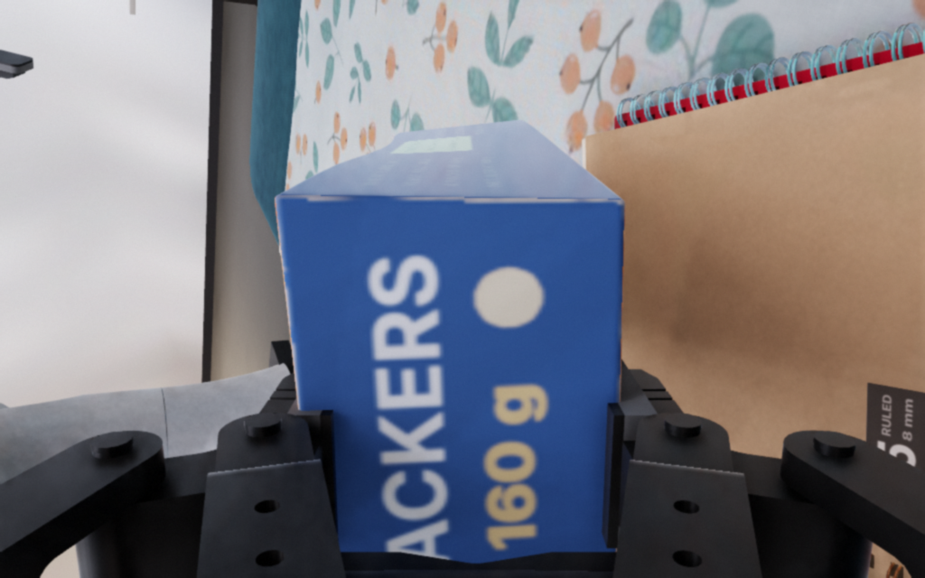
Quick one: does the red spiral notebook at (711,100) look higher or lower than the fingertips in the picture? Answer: In the picture, the red spiral notebook at (711,100) appears higher than the fingertips.
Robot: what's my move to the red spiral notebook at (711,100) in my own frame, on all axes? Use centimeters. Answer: 9.1 centimeters to the right, 5.7 centimeters up and 15.2 centimeters forward from the fingertips.
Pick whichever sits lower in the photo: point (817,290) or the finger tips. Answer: In the photo, the finger tips appear lower than point (817,290).
